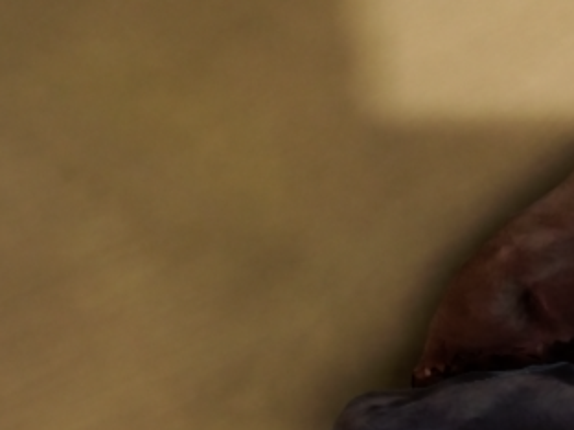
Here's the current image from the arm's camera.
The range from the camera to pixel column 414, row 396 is 19 centimeters.
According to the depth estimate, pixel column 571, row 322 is 18 centimeters from the camera.
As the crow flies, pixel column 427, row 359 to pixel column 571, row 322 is 3 centimeters.
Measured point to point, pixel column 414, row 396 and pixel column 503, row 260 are 3 centimeters apart.
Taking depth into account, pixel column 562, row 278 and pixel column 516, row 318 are 1 centimeter apart.
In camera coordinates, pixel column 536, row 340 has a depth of 18 centimeters.
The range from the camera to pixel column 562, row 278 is 17 centimeters.
